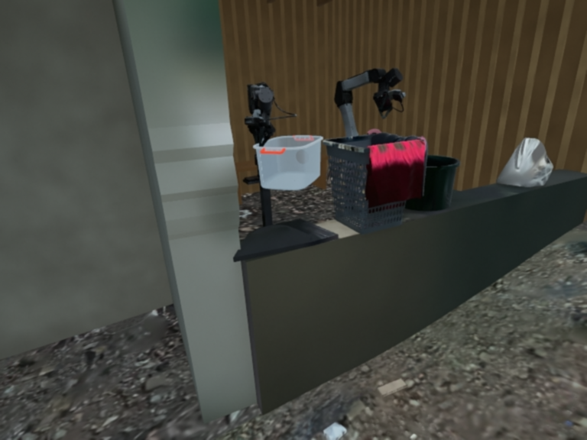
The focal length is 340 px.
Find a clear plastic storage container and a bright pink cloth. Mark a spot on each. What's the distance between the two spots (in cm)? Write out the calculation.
Clear plastic storage container: pixel (303, 168), depth: about 131.1 cm
Bright pink cloth: pixel (396, 182), depth: about 142.5 cm
Difference across the image: about 39.4 cm
Depth difference = 142.5 - 131.1 = 11.4 cm
Distance = sqrt(difference across the image^2 + depth difference^2) = sqrt(39.4^2 + 11.4^2) = 41.0 cm
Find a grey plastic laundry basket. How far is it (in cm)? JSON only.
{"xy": [346, 146], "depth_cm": 140.1}
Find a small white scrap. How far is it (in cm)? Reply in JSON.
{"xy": [333, 435], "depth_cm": 145.2}
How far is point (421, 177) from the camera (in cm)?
146.6
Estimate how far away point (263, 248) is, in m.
1.369
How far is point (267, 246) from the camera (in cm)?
138.7
